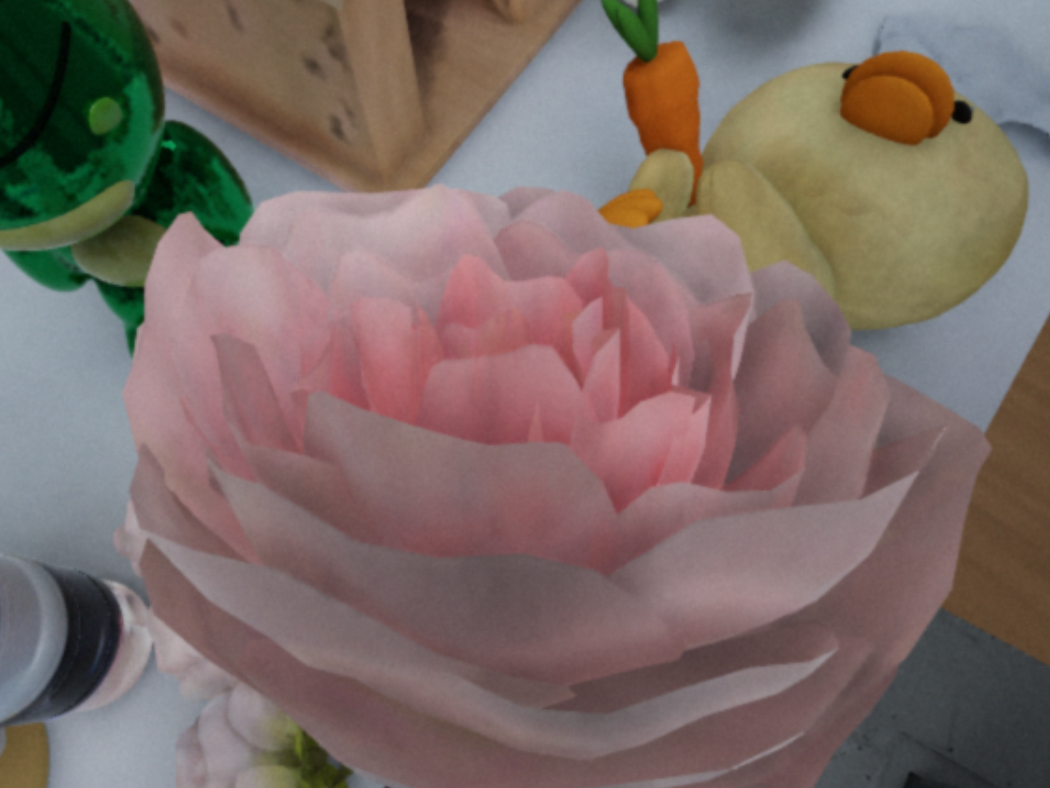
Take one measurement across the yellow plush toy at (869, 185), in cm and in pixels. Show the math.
Real size ≈ 19.0 cm
Edge pixels: (627, 110), (1020, 233)
Size in pixels = √((1020 − 627)² + (233 − 110)²) = 412 px
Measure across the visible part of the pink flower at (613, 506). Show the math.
Real size ≈ 7.4 cm
Edge pixels: (133, 479), (963, 526)
Size in pixels = √((963 − 133)² + (526 − 479)²) = 831 px
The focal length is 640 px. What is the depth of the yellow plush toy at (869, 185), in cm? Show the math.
Distance = focal length × real size ÷ size in pixels = 640 × 19.0 ÷ 412 = 29.5 cm
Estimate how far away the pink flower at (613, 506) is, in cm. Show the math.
Distance = focal length × real size ÷ size in pixels = 640 × 7.4 ÷ 831 = 5.7 cm
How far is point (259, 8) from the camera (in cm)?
34.2
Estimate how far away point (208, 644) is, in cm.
6.6
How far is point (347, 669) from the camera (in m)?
0.052
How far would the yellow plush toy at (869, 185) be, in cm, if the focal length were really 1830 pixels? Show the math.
Distance = focal length × real size ÷ size in pixels = 1830 × 19.0 ÷ 412 = 84.4 cm
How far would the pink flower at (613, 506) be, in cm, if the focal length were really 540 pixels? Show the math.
Distance = focal length × real size ÷ size in pixels = 540 × 7.4 ÷ 831 = 4.8 cm
